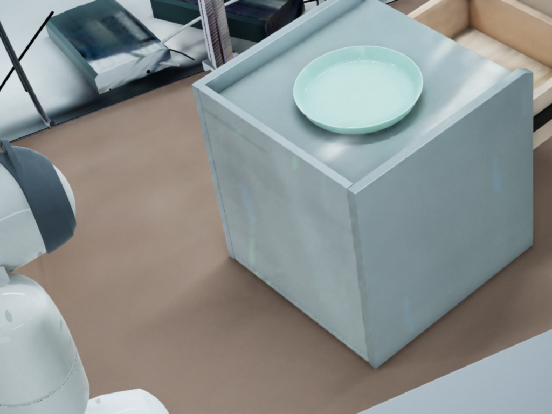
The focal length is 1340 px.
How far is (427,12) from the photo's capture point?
2.17 m

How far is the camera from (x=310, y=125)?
189.0 centimetres

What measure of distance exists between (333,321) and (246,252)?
204 mm

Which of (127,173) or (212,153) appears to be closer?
(212,153)

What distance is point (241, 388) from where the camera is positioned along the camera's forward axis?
6.525 ft

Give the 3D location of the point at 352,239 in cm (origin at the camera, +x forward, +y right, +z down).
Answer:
(181.1, 10.3, 4.3)

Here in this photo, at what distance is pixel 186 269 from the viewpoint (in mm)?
2181

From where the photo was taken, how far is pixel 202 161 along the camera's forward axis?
236.8cm

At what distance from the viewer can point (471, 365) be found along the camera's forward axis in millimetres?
460

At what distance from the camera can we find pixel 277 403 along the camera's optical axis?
1.96 metres

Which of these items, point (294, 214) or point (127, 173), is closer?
point (294, 214)

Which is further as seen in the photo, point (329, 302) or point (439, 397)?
point (329, 302)

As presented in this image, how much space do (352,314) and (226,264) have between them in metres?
0.31

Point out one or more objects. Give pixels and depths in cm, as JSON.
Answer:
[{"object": "mint green plate", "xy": [373, 76], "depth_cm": 194.4}]

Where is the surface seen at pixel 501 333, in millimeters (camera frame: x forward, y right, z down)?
(2001, 337, 189)

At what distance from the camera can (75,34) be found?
261.4 cm

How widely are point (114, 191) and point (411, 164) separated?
0.72m

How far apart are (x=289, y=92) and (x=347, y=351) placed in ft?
1.31
